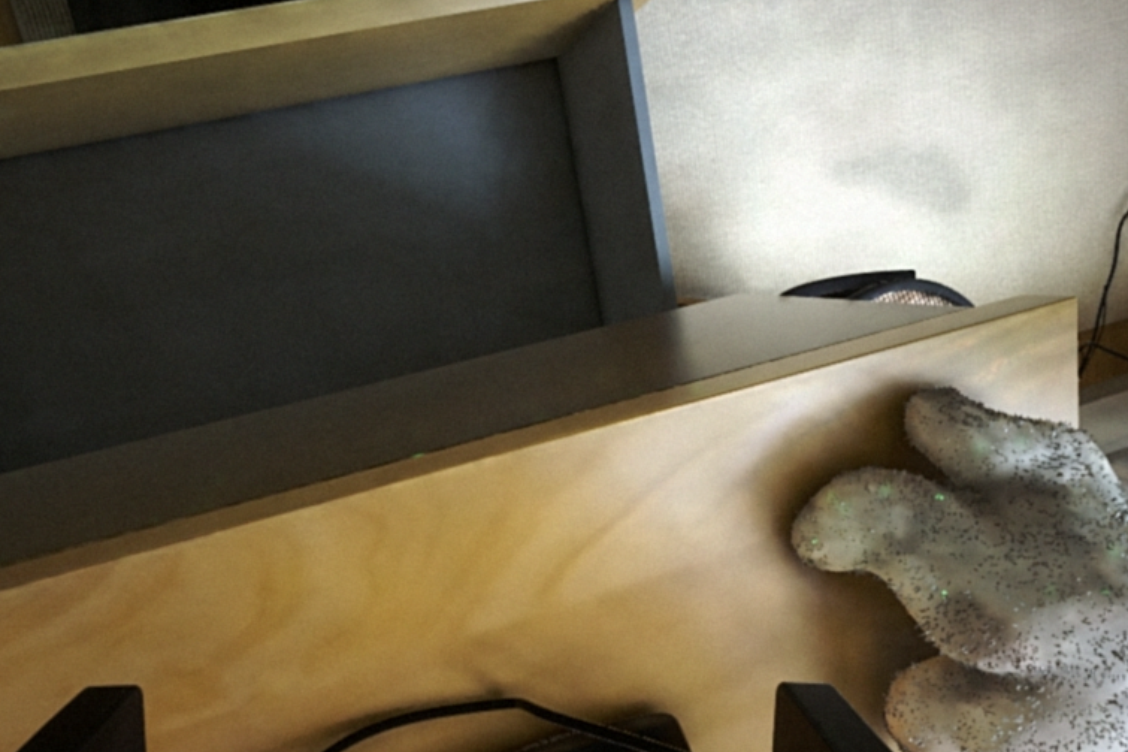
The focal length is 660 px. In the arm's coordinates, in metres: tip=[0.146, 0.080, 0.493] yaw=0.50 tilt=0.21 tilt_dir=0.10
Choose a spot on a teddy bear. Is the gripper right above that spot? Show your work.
Teddy bear: pixel (1054, 544)
Where the gripper would land: (371, 329)
Error right in the picture ≈ 0.208 m
Error up in the picture ≈ -0.025 m
Picture right, in the arm's axes = (cos(yaw), sin(yaw)) = (cos(0.50), sin(0.50)) = (0.878, 0.479)
Picture up, in the arm's axes = (-sin(yaw), cos(yaw)) = (-0.479, 0.878)
Move = error right · picture right + error up · picture up = 0.208 · (0.878, 0.479) + (-0.025) · (-0.479, 0.878) = (0.195, 0.078) m
New position = tip + move = (0.146, 0.080) + (0.195, 0.078) = (0.341, 0.158) m
Length of the move = √(0.195² + 0.078²) = 0.210 m
Lined up (within 0.02 m)? 0.210 ≥ 0.02, so no
